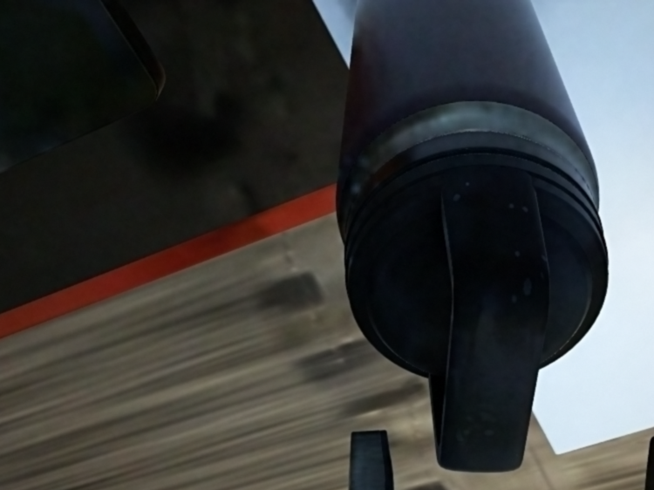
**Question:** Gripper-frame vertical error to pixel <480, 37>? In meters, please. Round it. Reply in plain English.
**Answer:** The gripper's vertical error to pixel <480, 37>, expressed in its own frame, is 0.09 meters up.

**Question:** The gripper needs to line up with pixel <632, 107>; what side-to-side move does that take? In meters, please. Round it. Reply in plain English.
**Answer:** The lateral shift required before the jaws line up with pixel <632, 107> is 0.12 meters right.

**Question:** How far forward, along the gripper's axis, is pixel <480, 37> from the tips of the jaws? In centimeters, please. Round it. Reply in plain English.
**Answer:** The forward offset of pixel <480, 37> from the gripper's fingertips along the gripper's axis is 13 centimeters.

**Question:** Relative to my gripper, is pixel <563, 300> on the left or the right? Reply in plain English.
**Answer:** Aligning the TCP with pixel <563, 300> requires a shift to the right.

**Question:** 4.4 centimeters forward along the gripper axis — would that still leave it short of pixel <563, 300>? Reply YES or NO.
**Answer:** YES

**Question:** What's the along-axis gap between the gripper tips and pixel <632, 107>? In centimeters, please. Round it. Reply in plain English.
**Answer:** The approach-axis offset between the TCP and pixel <632, 107> is 30 centimeters.

